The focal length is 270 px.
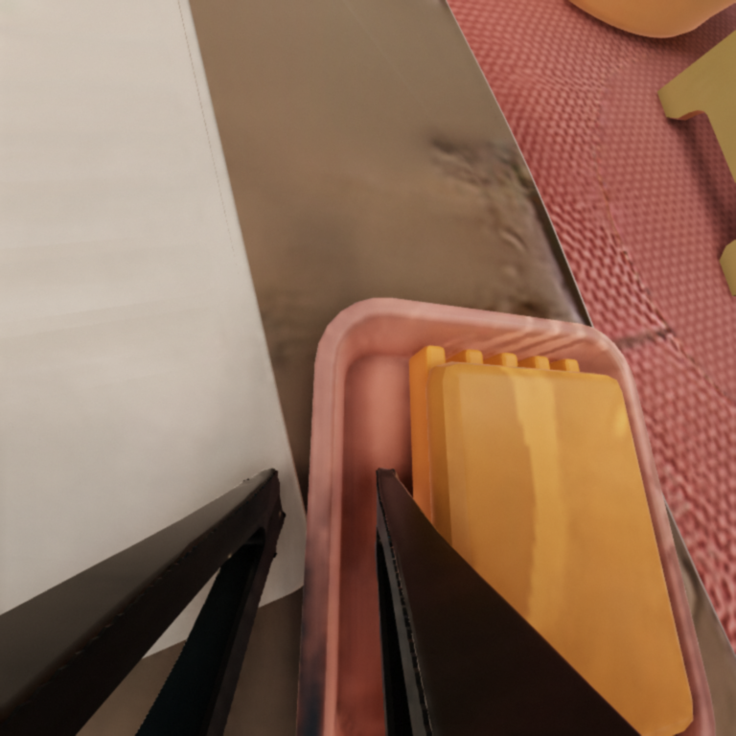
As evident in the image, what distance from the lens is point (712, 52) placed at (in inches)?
8.19

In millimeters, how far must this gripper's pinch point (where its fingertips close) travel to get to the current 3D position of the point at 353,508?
13

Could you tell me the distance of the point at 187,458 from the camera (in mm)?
76

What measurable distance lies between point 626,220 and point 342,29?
0.715ft

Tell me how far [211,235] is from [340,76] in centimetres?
10.9

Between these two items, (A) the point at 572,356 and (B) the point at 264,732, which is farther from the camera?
(A) the point at 572,356

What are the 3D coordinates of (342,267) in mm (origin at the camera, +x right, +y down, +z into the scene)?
(-10, -39, 104)

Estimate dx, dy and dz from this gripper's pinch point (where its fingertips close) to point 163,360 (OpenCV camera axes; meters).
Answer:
(-0.050, -0.036, 0.005)

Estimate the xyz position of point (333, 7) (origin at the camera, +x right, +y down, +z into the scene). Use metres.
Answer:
(-0.018, -0.187, 0.139)

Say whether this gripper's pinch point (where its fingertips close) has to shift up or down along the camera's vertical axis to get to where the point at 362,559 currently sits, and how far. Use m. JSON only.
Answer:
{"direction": "down", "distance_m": 0.023}

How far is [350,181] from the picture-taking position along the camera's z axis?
115 millimetres

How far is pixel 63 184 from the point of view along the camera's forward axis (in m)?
0.086

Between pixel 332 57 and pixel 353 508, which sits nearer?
pixel 353 508

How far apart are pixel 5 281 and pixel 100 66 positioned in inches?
3.50

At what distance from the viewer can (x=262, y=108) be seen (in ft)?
0.368

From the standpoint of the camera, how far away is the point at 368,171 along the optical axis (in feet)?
0.389

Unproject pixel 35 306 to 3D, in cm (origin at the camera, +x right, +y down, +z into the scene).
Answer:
(-9.5, -1.8, 7.7)

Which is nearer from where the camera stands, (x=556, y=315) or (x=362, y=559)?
(x=362, y=559)

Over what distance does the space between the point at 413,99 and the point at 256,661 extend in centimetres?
23.2

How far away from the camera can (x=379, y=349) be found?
9.0 centimetres

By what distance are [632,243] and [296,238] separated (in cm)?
23.5

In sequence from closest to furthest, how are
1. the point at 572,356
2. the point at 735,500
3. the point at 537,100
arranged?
the point at 572,356 → the point at 735,500 → the point at 537,100

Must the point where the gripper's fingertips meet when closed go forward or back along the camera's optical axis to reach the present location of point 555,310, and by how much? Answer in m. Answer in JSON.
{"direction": "forward", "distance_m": 0.052}

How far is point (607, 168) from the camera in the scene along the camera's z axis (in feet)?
0.663

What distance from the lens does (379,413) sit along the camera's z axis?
3.52 inches

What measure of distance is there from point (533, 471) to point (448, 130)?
0.551 ft

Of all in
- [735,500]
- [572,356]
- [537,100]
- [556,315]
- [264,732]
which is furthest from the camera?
[537,100]
